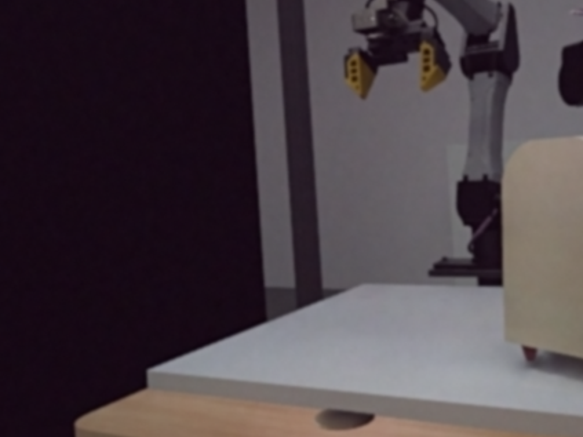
<question>How far from the cream dome topped box at pixel (572,215) is pixel (514,265)? Tell me briefly.</question>
<answer>Around 8.4 centimeters.</answer>
<question>How far from pixel (481,243) is pixel (523,269)? Tell me briefly.</question>
<answer>Around 52.7 centimeters.</answer>
<question>How far from pixel (520,199) is pixel (477,247)? Tell me briefly.</question>
<answer>Around 54.0 centimeters.</answer>
<question>How far from pixel (558,288) is pixel (525,159)? Tell me briefly.</question>
<answer>Around 12.5 centimeters.</answer>
<question>I'd like the distance from the camera to the cream dome topped box at pixel (572,215). Tell me briefly.</question>
<answer>Roughly 59.8 centimeters from the viewpoint.</answer>
